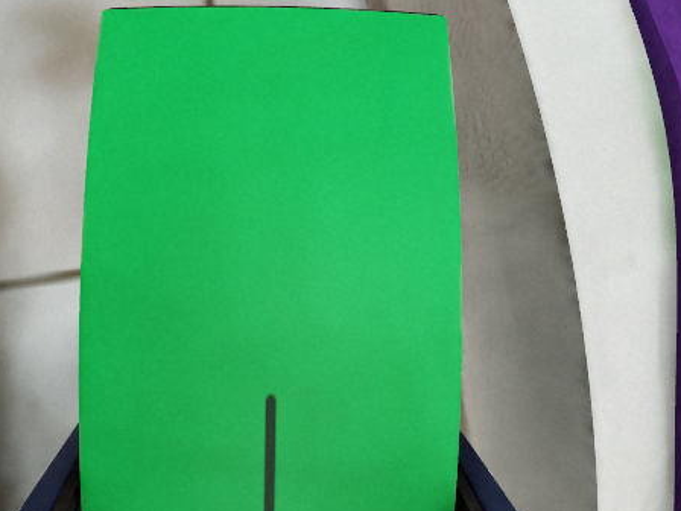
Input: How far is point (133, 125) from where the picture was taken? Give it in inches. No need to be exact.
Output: 4
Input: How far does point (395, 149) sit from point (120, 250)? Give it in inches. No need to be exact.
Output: 2
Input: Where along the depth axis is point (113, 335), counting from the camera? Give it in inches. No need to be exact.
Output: 3
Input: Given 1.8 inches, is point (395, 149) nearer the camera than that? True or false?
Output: false
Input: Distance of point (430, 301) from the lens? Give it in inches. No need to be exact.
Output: 4
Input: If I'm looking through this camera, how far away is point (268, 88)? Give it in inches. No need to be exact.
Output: 4
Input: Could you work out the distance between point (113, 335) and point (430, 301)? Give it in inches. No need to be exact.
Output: 2
